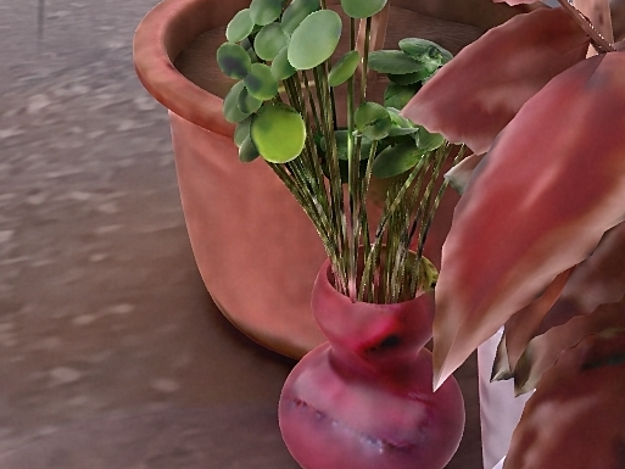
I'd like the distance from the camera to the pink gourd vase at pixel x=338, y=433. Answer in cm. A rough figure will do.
63 cm
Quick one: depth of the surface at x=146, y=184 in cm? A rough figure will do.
94 cm
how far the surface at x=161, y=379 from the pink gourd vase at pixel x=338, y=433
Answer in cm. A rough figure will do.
15 cm
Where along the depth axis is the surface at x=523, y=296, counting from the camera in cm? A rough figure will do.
20 cm
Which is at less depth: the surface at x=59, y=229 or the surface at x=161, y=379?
the surface at x=161, y=379
